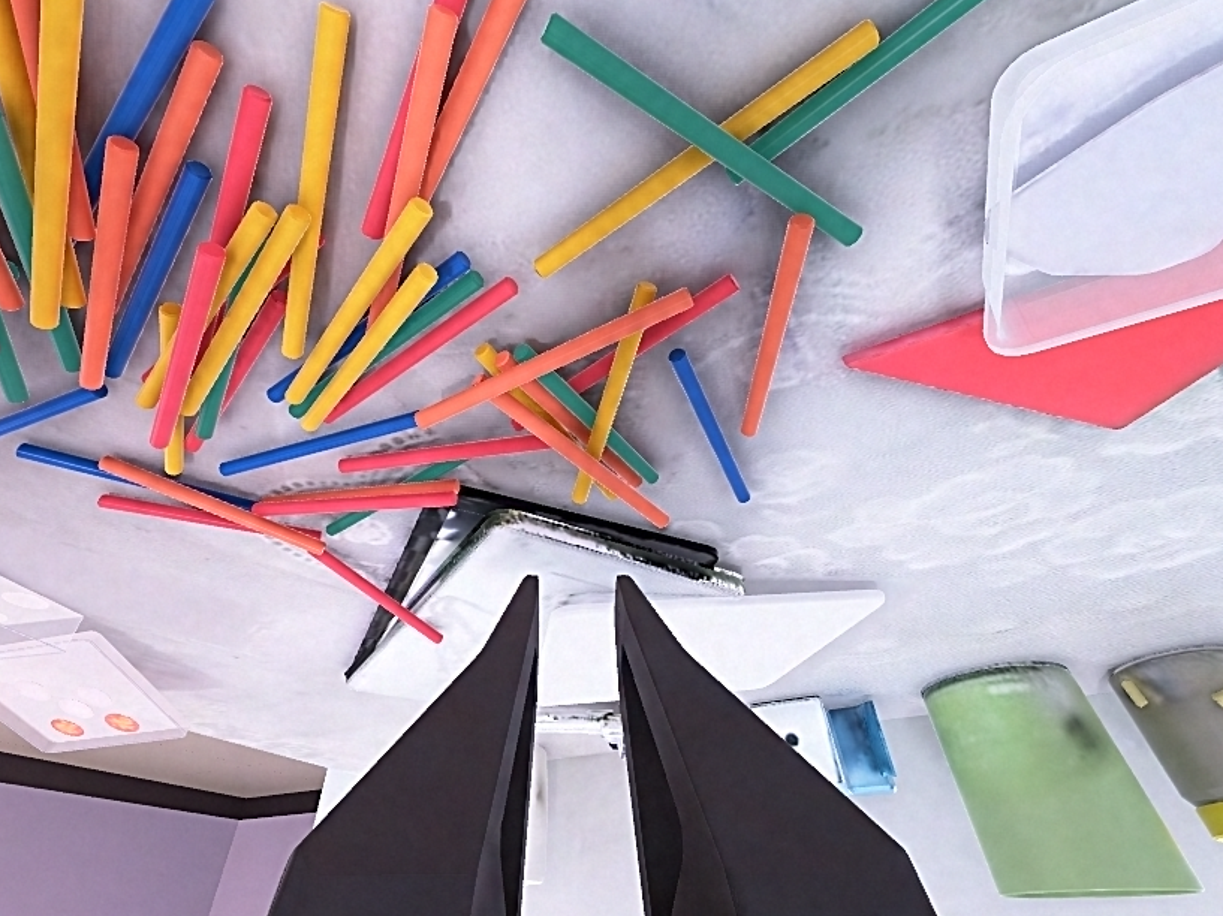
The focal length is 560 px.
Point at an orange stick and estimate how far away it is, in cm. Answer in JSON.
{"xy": [797, 246], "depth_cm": 11.3}
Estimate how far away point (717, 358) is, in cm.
15.3
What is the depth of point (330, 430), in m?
0.175
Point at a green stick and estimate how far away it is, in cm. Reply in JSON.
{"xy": [855, 83], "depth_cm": 9.9}
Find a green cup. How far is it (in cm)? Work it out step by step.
Location: (1044, 825)
Opposite edges: (977, 841), (1120, 753)
Size in the image = √((1120 − 977)² + (841 − 753)²) = 168 px
True size ≈ 8.7 cm
Depth = focal length × true size / size in the image = 560 × 8.7 / 168 = 29.0 cm
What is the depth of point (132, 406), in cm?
16.7
